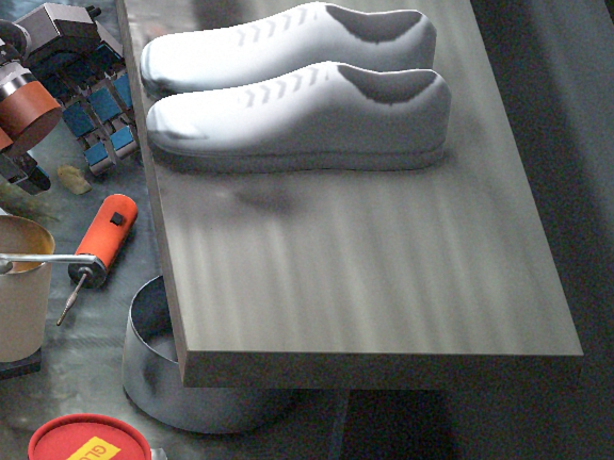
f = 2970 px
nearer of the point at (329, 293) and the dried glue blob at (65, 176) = point at (329, 293)
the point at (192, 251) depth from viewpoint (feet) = 8.7
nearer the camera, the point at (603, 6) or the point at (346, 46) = point at (346, 46)
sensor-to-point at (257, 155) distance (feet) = 9.0
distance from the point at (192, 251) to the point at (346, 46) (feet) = 1.0
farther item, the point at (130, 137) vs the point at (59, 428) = point at (130, 137)
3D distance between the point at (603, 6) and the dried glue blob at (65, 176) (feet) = 2.5
